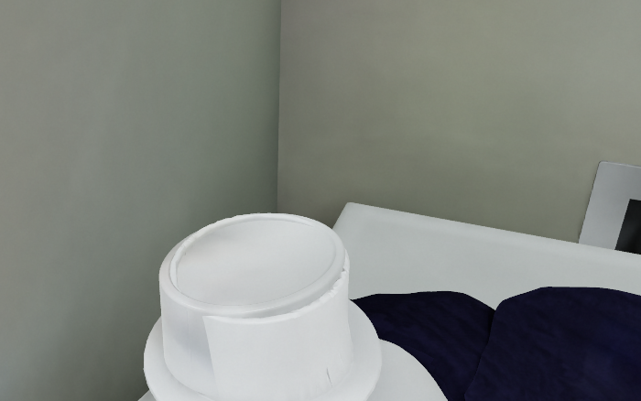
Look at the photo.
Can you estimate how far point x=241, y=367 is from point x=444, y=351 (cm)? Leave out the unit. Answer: 26.1
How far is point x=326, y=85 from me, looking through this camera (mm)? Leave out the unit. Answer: 908
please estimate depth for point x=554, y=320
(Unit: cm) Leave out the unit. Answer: 44.7
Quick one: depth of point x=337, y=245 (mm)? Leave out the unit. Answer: 198
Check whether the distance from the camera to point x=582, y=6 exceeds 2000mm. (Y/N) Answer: N
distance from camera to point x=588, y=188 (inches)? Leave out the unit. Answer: 34.6
